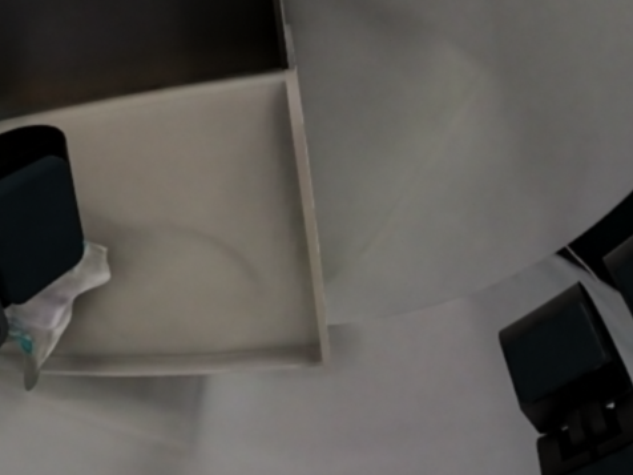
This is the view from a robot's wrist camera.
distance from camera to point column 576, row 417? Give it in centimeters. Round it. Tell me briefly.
Around 10 cm.
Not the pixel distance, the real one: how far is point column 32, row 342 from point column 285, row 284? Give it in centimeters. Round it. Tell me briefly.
Around 13 cm.
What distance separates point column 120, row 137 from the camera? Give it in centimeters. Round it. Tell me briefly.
Roughly 16 cm from the viewpoint.
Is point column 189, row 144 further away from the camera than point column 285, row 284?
No.
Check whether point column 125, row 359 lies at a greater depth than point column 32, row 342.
Yes.
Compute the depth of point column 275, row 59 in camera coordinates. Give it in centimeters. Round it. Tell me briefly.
The camera is 20 cm from point column 275, row 59.
